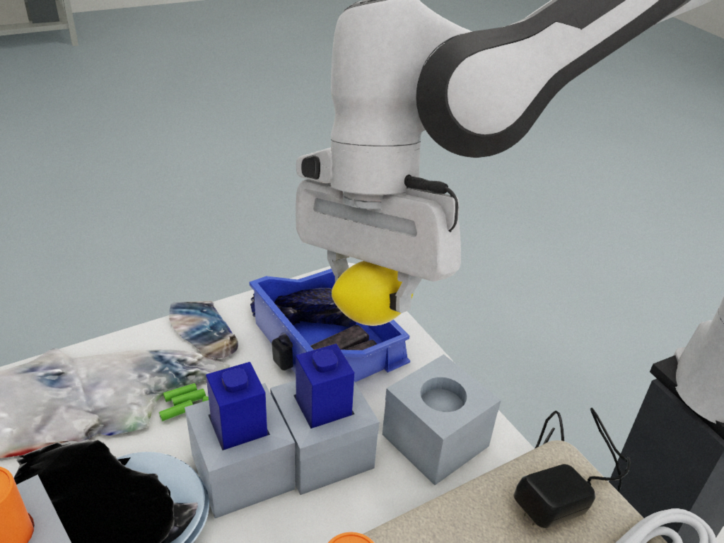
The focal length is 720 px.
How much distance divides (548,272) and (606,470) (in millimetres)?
776

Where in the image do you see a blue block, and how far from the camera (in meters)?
(321,384), 0.728 meters

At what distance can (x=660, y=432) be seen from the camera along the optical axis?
1101 millimetres

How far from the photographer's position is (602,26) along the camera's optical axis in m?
0.563

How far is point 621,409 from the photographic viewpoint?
1.880 metres

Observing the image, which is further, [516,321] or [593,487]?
[516,321]

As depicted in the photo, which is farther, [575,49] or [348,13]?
[348,13]

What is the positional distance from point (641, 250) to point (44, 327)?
1.919 metres

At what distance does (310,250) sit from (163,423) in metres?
1.529

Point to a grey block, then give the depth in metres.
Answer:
(445, 433), 0.764 metres

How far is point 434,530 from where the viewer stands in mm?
709

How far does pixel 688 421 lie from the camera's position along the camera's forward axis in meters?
1.044

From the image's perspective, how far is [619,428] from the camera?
5.990 feet

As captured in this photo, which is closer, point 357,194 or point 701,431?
point 357,194

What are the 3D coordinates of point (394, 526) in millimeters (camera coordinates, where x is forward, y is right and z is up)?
(711, 32, -253)

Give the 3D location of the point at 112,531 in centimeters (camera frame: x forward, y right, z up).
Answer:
(67.8, -23.6, -24.6)

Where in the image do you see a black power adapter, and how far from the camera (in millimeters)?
(540, 488), 698 millimeters

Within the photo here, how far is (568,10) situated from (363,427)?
1.483ft

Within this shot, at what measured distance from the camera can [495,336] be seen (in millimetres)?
2079

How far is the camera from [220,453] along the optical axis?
72.8 centimetres
